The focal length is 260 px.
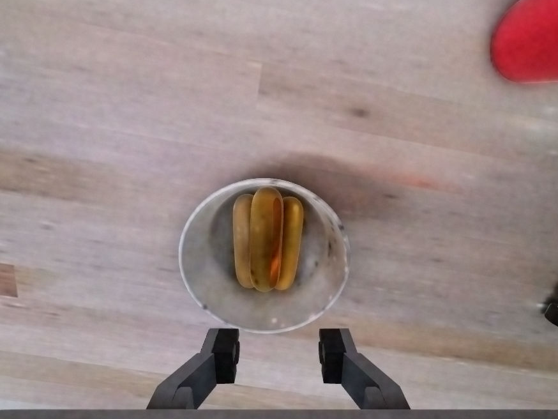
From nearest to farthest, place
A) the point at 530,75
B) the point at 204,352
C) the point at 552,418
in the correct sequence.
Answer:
the point at 552,418 < the point at 204,352 < the point at 530,75

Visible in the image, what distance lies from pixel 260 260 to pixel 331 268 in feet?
0.175

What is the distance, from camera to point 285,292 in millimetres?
210

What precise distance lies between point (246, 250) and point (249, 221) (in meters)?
0.022

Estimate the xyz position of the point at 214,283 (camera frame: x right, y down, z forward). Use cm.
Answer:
(-4.9, 5.6, 19.5)

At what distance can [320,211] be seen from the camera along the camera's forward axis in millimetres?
178

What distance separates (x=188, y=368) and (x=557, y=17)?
0.237 m

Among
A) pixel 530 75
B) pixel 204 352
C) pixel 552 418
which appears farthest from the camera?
pixel 530 75

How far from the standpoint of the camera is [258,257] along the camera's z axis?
17.2cm

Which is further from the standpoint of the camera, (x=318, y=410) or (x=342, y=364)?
(x=342, y=364)

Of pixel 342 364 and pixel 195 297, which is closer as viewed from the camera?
pixel 342 364

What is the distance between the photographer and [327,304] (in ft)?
0.581

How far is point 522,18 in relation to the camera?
0.470 ft

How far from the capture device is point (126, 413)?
0.083m

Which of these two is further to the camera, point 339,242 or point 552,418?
point 339,242

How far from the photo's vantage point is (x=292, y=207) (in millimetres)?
180

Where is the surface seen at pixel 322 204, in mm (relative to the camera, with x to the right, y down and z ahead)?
(26, -3, 154)

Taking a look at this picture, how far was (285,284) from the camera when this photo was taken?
19.8cm

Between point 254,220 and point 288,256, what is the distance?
0.042m

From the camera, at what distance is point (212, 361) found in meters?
0.115

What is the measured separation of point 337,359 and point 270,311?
0.088m

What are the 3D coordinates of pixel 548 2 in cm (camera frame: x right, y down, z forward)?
(13.9, -10.6, 12.8)
